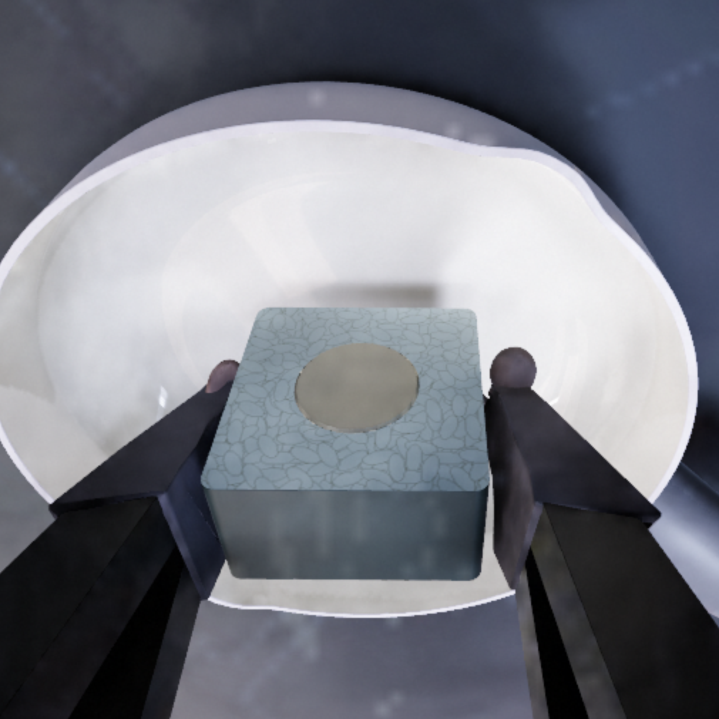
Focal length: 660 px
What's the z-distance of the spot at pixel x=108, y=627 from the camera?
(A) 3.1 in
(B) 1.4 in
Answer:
(A)
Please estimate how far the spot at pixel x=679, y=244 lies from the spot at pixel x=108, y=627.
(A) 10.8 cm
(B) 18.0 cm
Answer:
(A)
